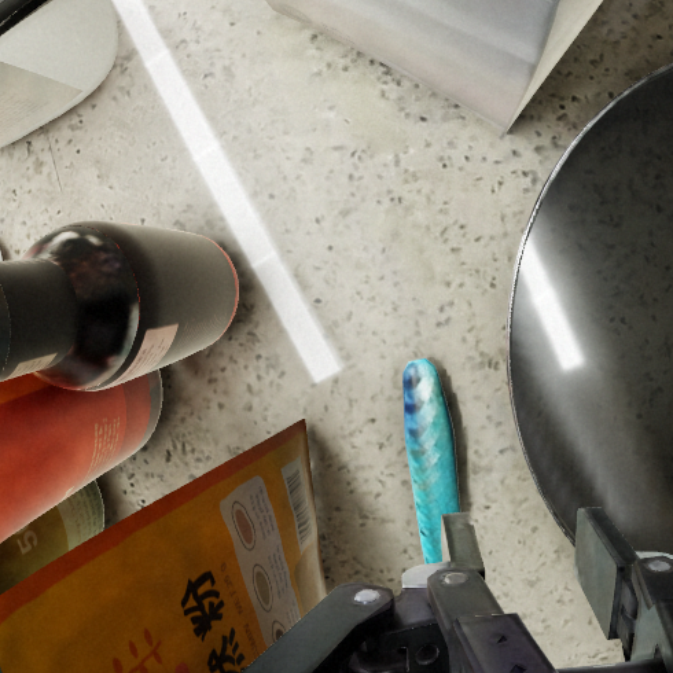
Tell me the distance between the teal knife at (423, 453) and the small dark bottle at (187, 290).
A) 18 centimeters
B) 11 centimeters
B
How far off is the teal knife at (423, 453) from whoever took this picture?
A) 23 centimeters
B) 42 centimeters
A
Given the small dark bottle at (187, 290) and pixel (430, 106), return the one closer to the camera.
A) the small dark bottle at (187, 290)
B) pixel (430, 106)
A
